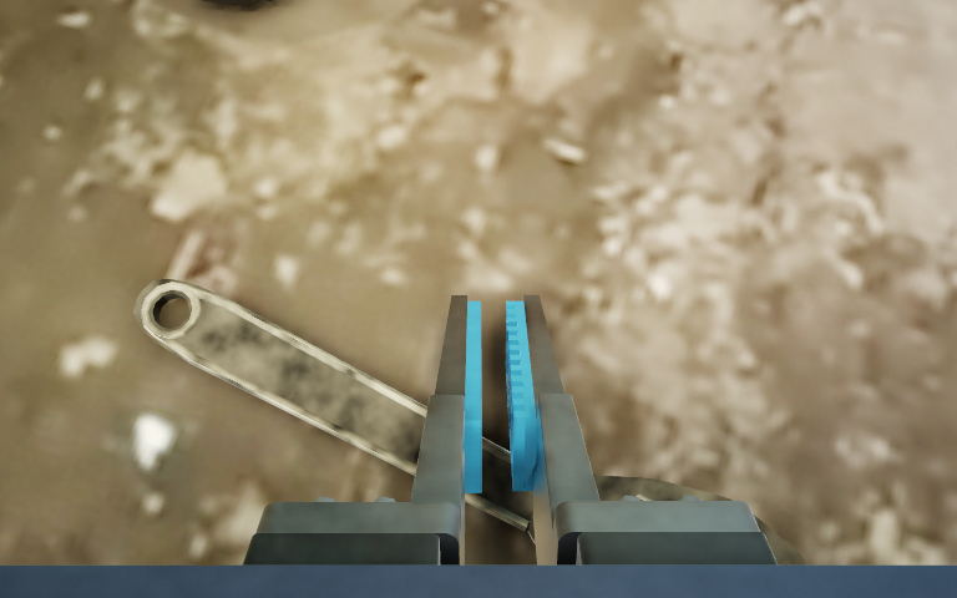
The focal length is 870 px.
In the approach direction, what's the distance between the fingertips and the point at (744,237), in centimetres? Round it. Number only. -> 3
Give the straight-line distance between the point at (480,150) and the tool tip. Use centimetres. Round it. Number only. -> 5
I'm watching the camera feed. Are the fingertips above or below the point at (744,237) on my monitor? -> below
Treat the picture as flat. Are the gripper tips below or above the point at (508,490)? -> above
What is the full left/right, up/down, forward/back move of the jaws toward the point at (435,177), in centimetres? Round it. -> left: 1, then up: 2, then forward: 4
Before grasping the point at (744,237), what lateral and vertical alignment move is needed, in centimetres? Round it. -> right: 6, then up: 1
